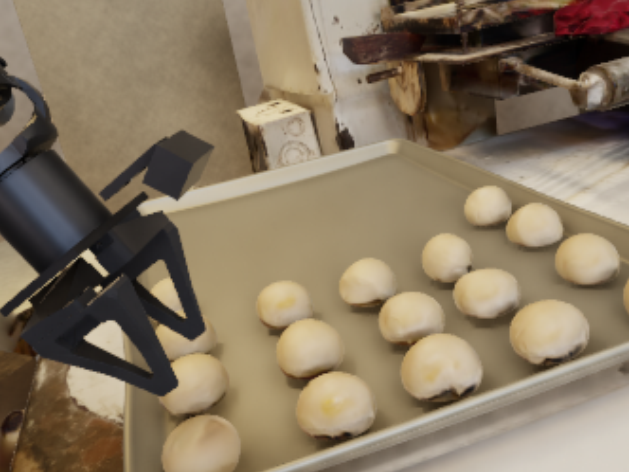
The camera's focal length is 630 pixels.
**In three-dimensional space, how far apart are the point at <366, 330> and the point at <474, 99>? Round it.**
0.70 m

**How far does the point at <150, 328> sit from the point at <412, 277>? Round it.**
0.34 m

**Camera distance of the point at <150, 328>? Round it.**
0.36 m

